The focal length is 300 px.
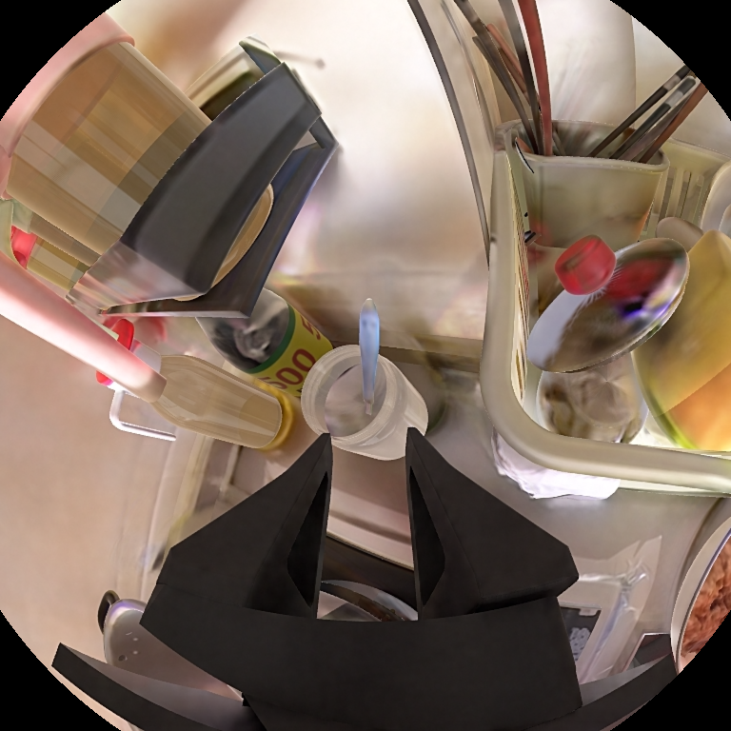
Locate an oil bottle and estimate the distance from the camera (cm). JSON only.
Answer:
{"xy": [199, 405], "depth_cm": 27.5}

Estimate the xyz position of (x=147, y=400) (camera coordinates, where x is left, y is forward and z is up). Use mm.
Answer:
(76, 86, -12)

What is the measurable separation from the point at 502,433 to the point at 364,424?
0.164 metres

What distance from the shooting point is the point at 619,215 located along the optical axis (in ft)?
0.561

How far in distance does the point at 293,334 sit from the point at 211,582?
0.762 ft

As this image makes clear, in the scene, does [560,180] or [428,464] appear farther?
[560,180]

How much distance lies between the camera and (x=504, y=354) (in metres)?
0.126

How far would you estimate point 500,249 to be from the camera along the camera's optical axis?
5.84 inches

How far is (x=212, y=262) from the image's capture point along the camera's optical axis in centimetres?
8.2

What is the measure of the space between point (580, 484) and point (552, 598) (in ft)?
0.732

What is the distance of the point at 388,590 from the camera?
24.7 cm

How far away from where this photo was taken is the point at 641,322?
4.59 inches

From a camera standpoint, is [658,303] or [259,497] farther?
[658,303]

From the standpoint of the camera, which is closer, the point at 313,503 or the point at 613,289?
the point at 313,503

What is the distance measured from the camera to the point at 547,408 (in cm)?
19.6

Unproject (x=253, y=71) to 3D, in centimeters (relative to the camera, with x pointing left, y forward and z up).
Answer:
(4.9, 8.2, 13.0)

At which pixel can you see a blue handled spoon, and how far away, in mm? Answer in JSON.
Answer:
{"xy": [367, 325], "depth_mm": 218}

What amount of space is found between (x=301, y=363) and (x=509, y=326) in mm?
193

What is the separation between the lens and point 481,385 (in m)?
0.128

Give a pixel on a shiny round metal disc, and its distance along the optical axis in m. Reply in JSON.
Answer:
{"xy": [640, 286], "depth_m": 0.127}

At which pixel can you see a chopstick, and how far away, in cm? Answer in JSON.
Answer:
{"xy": [521, 111], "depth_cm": 14.2}
